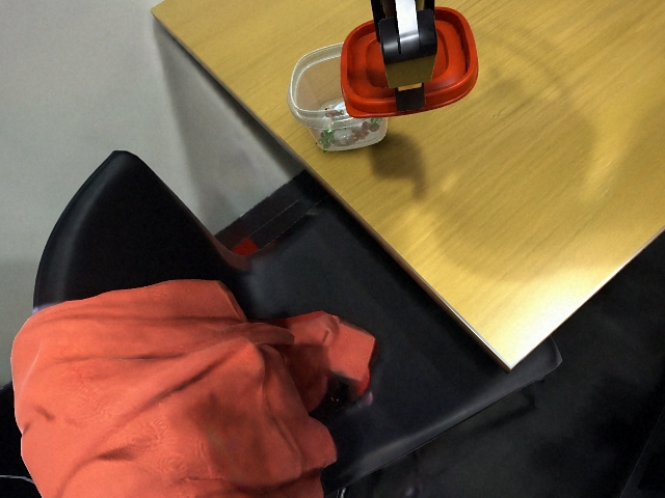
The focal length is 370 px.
### What's farther from the viewpoint: the spot at pixel [597, 107] or the spot at pixel [646, 181]?
The spot at pixel [597, 107].

### how far away is the spot at pixel [529, 214] from the camera in this shot
Use mm.
348 millimeters.

### The spot at pixel [543, 372] nearer to the lens than the spot at pixel [453, 186]? Write 1 for yes and 0 for no.
0

### The spot at pixel [365, 338] is it farther from camera than the spot at pixel [601, 274]? Write 1 for yes and 0 for no.
1

